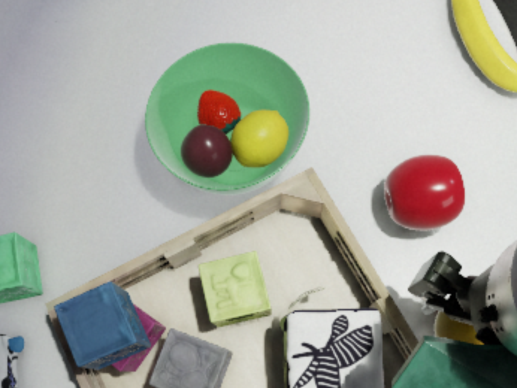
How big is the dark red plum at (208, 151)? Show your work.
Real size: about 5.0 cm
Opposite edges: (183, 139), (230, 163)
Size in pixels = sqrt((230 - 183)^2 + (163 - 139)^2) = 53 px
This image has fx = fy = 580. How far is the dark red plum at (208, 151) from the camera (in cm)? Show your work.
Distance = focal length * real size / size in pixels = 580 * 5.0 / 53 = 54.7 cm
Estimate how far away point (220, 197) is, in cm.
58.2
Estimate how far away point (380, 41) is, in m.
0.65
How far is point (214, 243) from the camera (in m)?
0.56
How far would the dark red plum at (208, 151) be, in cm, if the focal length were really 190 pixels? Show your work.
Distance = focal length * real size / size in pixels = 190 * 5.0 / 53 = 17.9 cm
